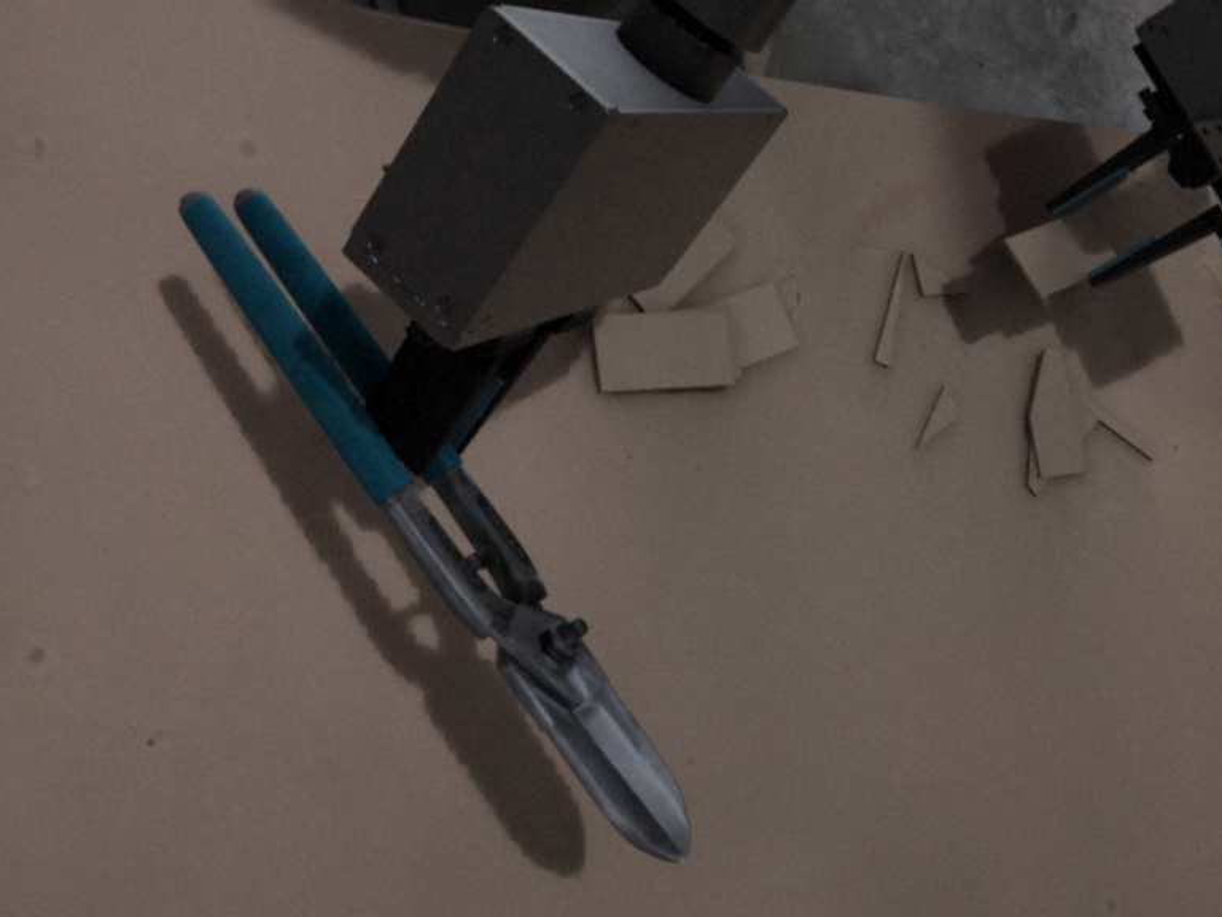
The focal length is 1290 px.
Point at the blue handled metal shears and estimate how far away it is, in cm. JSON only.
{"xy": [532, 661], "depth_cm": 42.9}
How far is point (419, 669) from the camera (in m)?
0.52
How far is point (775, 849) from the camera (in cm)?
58.6
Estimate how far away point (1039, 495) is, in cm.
72.4
